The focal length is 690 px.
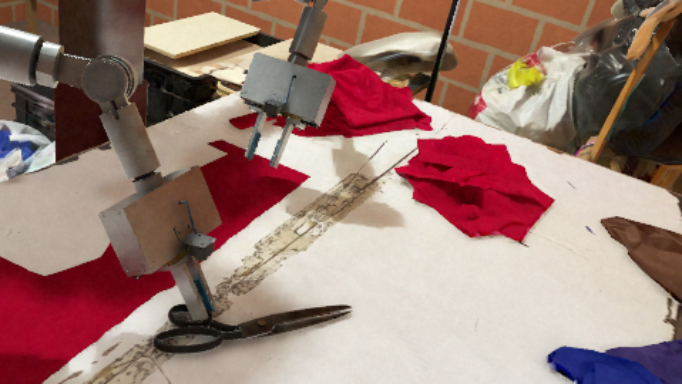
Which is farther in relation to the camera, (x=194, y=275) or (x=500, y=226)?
(x=500, y=226)

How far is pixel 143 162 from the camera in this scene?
0.801 meters

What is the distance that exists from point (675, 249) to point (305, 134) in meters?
0.718

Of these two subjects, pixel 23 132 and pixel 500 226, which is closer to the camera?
pixel 500 226

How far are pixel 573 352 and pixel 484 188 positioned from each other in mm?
411

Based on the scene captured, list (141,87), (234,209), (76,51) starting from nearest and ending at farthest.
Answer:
(234,209) → (76,51) → (141,87)

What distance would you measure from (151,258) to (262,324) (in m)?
0.171

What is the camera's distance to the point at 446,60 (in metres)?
2.279

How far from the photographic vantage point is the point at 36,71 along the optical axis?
79.1 centimetres

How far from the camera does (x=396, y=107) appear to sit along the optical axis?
5.128ft

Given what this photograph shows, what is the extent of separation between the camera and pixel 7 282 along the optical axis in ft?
2.807

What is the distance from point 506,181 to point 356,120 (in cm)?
34.6

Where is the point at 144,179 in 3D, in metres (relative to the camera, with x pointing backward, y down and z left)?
(-0.807, -0.014, 0.232)

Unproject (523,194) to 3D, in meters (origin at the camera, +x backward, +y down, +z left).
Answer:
(-1.310, 0.005, -0.340)

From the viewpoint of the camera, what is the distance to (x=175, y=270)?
2.763ft

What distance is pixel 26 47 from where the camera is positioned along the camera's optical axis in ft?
2.568

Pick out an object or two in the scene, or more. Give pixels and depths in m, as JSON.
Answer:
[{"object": "dark metal scissors", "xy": [302, 319], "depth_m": 0.900}, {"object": "large red fabric sheet", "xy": [9, 370], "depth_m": 0.733}, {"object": "board", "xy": [172, 41], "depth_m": 2.310}]

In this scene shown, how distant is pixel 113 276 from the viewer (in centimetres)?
90.9
